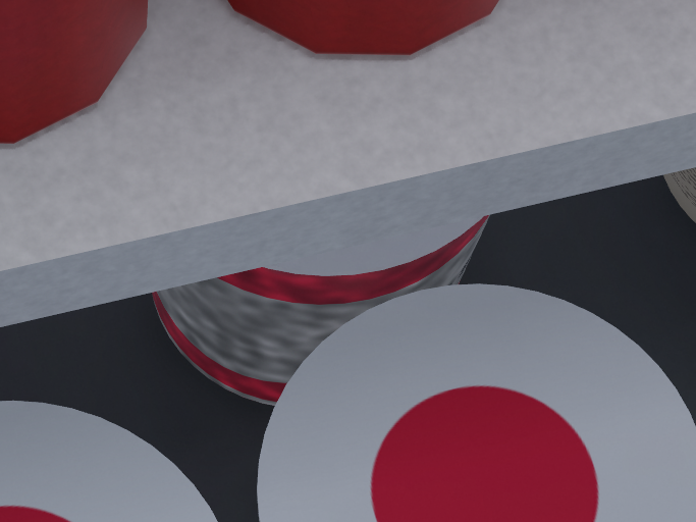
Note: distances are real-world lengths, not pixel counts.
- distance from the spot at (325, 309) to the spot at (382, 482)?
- 67 millimetres.
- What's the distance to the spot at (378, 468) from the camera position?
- 1057 millimetres.
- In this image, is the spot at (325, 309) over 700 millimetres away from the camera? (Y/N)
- Y.
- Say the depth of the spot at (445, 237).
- 1083 millimetres.
